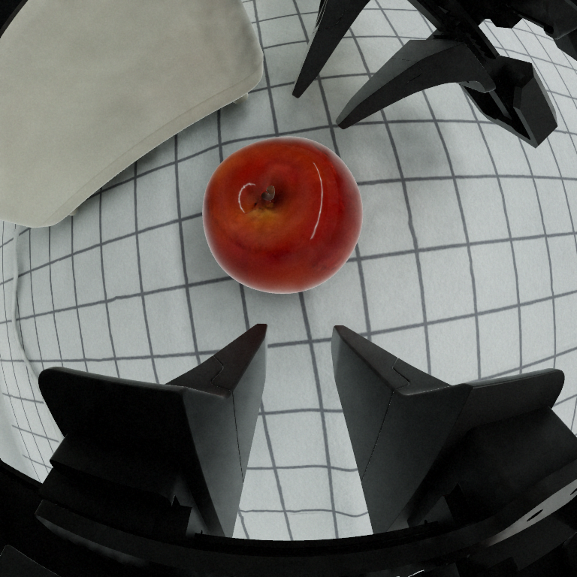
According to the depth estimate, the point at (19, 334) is 220 mm from the camera.
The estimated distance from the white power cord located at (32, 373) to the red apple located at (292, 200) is 317 mm.
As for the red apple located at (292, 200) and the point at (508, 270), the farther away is the point at (508, 270).
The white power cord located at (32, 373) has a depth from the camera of 209 mm.
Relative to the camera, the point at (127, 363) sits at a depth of 197 mm.
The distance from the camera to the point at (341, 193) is 109 mm.
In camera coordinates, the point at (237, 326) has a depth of 185 mm.
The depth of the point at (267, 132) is 180 mm.
